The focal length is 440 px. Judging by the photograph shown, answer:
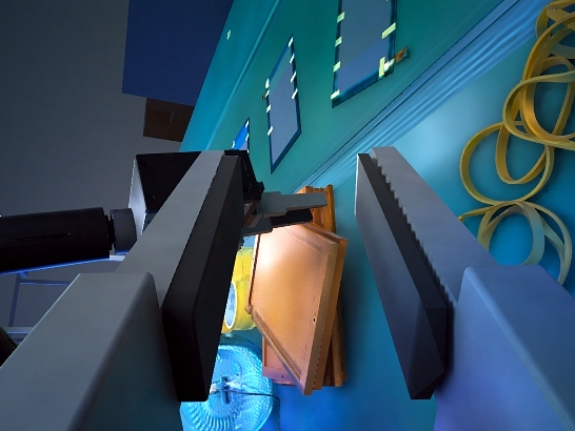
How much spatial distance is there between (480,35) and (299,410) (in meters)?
0.512

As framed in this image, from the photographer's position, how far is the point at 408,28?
0.475 metres

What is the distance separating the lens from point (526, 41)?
32.6 cm

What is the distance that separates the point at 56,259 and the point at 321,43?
20.47 inches

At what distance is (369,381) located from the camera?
18.37 inches

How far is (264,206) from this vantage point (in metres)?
0.384

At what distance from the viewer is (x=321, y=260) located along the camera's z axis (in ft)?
1.518

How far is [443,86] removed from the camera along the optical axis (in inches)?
15.91

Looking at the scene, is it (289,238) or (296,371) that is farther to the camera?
(289,238)

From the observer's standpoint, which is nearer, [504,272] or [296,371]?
[504,272]

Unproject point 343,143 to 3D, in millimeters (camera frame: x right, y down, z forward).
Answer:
(74, -95, 584)

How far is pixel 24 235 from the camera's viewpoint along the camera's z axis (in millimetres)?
305

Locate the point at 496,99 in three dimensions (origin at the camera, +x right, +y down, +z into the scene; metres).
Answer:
(0.162, -0.090, 0.346)

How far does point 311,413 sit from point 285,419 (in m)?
0.093

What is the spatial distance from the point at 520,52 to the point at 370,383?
338mm

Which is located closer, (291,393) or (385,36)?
(385,36)

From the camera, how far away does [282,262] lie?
57.6 centimetres
